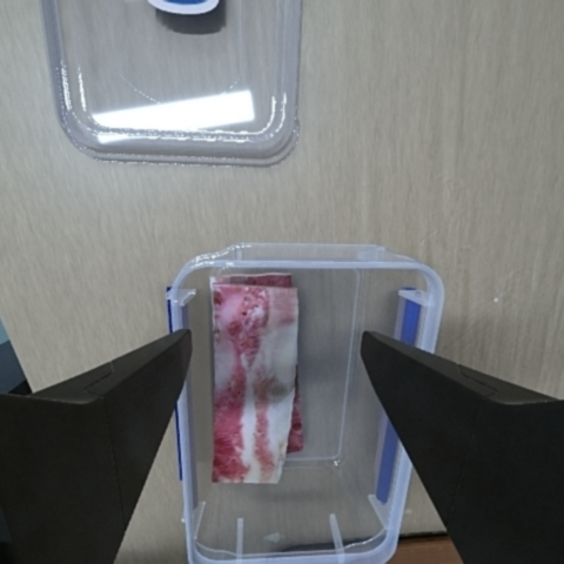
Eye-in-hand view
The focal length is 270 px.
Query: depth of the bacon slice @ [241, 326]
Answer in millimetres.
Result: From the viewpoint of this photo, the bacon slice @ [241, 326] is 178 millimetres away.
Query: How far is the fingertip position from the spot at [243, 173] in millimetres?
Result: The separation between the fingertips and the spot at [243, 173] measures 120 millimetres.
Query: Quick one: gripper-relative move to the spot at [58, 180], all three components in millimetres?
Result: The arm brings its fingertips to the spot at [58, 180] by translating the gripper 135 millimetres to the left, 68 millimetres up and 91 millimetres forward.
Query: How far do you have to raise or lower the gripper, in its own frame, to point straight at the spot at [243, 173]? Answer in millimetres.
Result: In gripper coordinates, the vertical correction needed to align with the spot at [243, 173] is 73 millimetres up.
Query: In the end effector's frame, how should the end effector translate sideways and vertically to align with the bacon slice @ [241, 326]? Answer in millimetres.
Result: To center the bacon slice @ [241, 326] on the tool axis, the gripper moves 19 millimetres to the left and 24 millimetres down.
